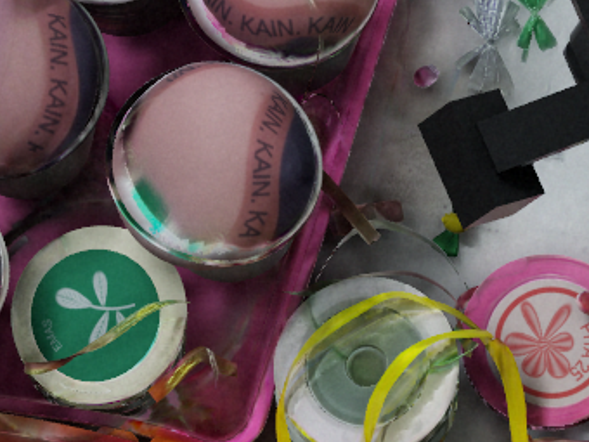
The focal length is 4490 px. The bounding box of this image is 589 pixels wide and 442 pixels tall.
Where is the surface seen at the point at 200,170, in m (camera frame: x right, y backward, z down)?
(-0.035, -1.644, -0.018)

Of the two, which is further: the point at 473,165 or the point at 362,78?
the point at 362,78

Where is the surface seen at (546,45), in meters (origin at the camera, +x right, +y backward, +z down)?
(0.100, -1.774, -0.069)

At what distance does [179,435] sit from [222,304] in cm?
6.4

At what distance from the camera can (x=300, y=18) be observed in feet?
5.451

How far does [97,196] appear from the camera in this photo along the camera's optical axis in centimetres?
176.2

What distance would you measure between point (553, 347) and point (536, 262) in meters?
0.034

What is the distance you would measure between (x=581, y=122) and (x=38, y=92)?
0.202 meters

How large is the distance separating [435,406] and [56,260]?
15.4cm

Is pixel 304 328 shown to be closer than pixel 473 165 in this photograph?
No

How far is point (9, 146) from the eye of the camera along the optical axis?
165.5 cm

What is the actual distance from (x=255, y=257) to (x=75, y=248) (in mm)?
76

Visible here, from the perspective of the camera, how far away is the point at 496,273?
174.4cm

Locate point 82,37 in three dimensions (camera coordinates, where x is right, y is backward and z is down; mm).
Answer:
(-79, -1672, -68)

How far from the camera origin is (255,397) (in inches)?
67.98

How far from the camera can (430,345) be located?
1.707 meters

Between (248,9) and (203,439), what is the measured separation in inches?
6.76

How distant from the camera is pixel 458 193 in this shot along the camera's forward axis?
5.304 feet

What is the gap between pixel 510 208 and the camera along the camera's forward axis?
161.7cm

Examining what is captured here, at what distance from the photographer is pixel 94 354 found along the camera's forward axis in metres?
1.692
